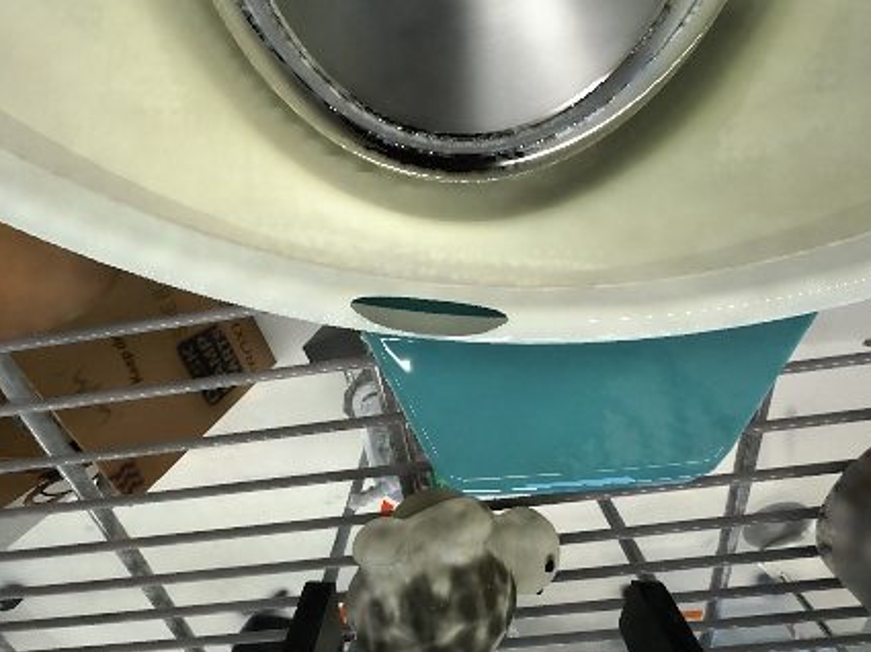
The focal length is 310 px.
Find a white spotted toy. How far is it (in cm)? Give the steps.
Location: (447, 550)
Opposite edges: (369, 522), (507, 633)
Span in the image = sqrt((507 - 369)^2 + (633 - 522)^2) = 177 px
Real span: about 4.5 cm
Depth = focal length * real span / span in the image = 310 * 4.5 / 177 = 7.9 cm
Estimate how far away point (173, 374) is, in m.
0.602
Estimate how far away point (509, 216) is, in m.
0.067
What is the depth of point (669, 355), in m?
0.024
